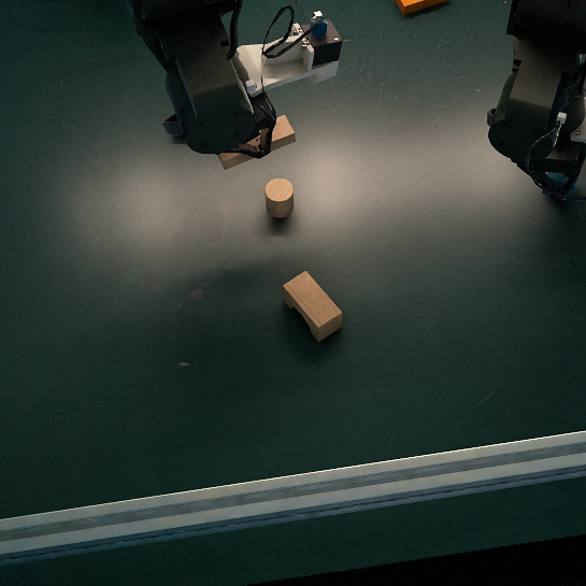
### How far into the scene is the natural wood arch block located at <306, 300>, counting from the camera? Say it as you would aloud.
One hundred eight centimetres.

### Guess how far the natural wood cylinder block located at <284, 197> is from the lens. Say it as you would aloud.
One hundred fourteen centimetres.

### Estimate the camera's range to point <93, 394>. Say it as you would aloud.
One hundred seven centimetres.

### Measure how far the natural wood arch block located at <306, 300> and the natural wood cylinder block located at <284, 197> are from each other. Say it as you would aloud.
Twelve centimetres.

### From this vantage point, how far off is point <502, 256>? Say it as you would aloud.
One hundred thirteen centimetres.

### Estimate depth: point <465, 30>. Say it as you would aloud.
One hundred twenty-eight centimetres.

### What is the depth value of point <153, 174>? Say it as you would aloud.
One hundred nineteen centimetres.

